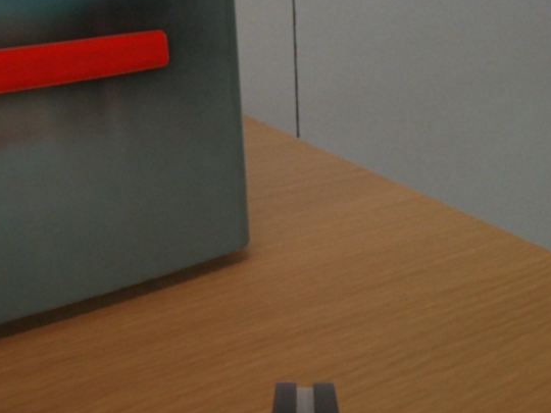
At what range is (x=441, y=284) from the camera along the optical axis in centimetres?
41.7

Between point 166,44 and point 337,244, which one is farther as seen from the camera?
point 337,244

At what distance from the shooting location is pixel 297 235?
1.637 ft

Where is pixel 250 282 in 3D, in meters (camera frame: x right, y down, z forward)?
(-0.018, 0.054, 0.431)

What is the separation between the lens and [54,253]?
37.3 cm

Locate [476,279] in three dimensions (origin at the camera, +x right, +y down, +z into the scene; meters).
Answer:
(0.138, 0.051, 0.420)

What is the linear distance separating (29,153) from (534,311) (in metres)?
0.317

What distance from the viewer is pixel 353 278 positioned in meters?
0.429

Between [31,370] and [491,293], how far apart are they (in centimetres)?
29.0

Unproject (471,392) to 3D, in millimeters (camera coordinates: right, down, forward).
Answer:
(102, 96, 315)

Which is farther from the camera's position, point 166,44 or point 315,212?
point 315,212

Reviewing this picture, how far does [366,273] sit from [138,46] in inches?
8.51

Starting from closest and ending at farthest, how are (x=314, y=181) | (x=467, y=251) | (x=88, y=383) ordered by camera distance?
(x=88, y=383), (x=467, y=251), (x=314, y=181)

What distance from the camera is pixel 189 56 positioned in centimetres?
37.9

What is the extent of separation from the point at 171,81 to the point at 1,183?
11.5 cm

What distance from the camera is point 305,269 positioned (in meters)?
0.444

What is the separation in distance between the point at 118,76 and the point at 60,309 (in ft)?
0.530

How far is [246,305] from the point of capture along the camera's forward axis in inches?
15.88

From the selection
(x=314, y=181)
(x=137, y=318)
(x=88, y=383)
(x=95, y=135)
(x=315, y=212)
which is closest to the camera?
(x=88, y=383)

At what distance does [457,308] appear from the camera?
38.8 cm

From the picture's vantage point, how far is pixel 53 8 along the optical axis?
12.96 inches

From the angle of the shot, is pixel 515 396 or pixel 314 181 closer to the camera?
pixel 515 396

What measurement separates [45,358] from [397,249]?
0.848ft
